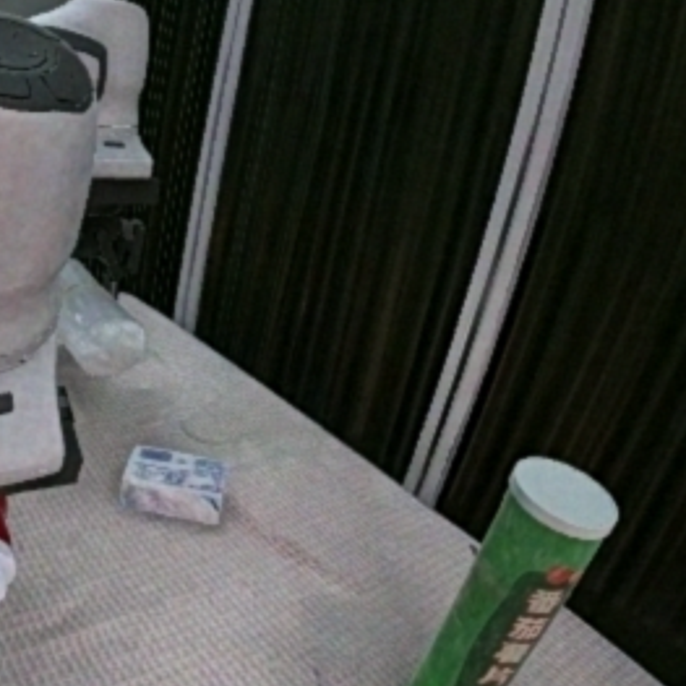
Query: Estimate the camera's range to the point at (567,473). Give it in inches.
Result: Its depth is about 15.8 inches.
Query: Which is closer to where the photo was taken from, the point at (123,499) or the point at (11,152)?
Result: The point at (11,152) is in front.
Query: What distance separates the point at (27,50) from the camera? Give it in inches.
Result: It's roughly 8.4 inches from the lens.
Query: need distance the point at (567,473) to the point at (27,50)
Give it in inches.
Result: approx 14.3 inches
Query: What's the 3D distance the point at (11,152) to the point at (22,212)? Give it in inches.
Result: That's roughly 1.0 inches.
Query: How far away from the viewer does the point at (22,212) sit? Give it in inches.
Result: 8.7 inches, roughly.
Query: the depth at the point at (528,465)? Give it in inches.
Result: 15.6 inches from the camera.
